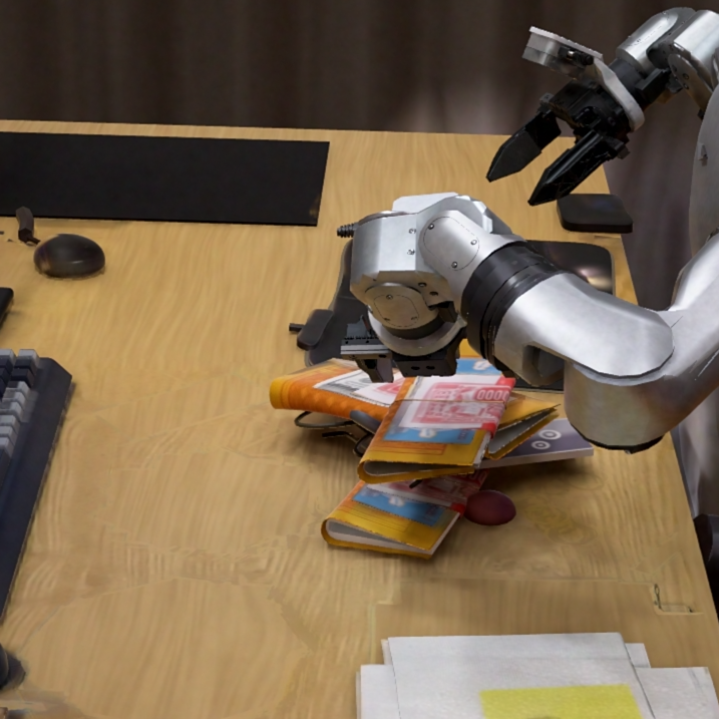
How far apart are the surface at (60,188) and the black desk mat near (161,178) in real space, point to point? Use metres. 0.11 meters.
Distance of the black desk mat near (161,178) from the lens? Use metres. 2.11 meters.
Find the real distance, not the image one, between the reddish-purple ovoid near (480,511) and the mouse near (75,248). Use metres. 0.59 meters.
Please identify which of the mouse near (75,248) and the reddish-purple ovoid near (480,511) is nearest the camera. The reddish-purple ovoid.
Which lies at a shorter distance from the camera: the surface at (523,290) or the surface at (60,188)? The surface at (523,290).
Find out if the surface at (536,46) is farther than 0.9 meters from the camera Yes.
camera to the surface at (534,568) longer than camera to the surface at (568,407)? Yes.
